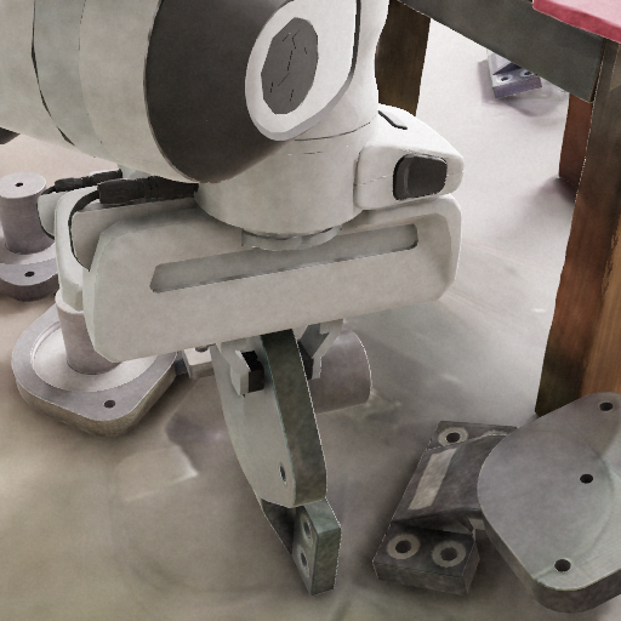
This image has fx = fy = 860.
(1) Is the grey bracket located at x=462, y=474 more than 1 m from where the picture was taken? Write 1 for yes and 0 for no.
Solution: 0
(2) how far away is the point at x=292, y=531 from the grey bracket located at x=462, y=474
(Unit: metres)
Solution: 0.121
(3) Estimate the camera's range to the point at x=537, y=609. (Unit: metres)
Solution: 0.562
(4) I'm wondering how far the point at x=120, y=22 is from the point at x=560, y=203. (Unit: metres)
Solution: 0.779
(5) Which is the closer of the two, the point at x=560, y=203 or the point at x=292, y=531?
Solution: point at x=292, y=531
(6) How far into the scene is the point at x=404, y=233, counting from the camera? (Unit: metres)
Solution: 0.453
(7) Give the depth of the point at x=577, y=328 relative to the camera. (Unit: metres)
Solution: 0.625
